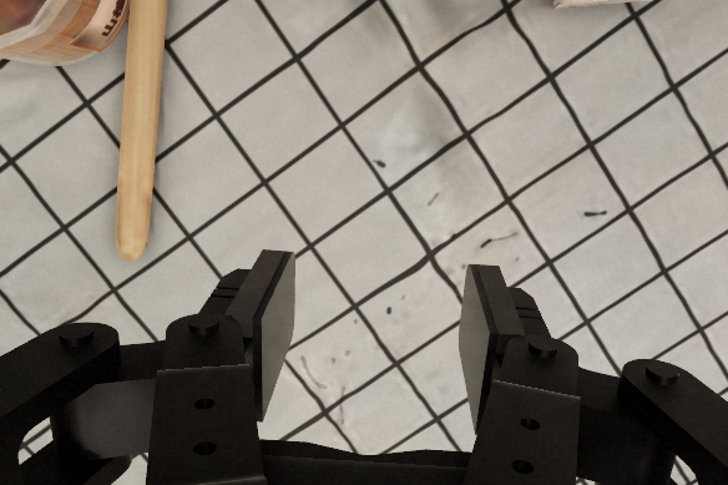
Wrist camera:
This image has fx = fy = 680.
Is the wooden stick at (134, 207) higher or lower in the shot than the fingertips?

higher

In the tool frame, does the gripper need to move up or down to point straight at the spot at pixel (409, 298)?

down

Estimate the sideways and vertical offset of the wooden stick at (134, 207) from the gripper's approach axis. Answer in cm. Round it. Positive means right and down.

(-12, 3)

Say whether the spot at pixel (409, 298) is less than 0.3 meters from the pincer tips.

yes

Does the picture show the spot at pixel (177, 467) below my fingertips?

yes

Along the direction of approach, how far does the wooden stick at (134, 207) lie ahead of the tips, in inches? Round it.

7

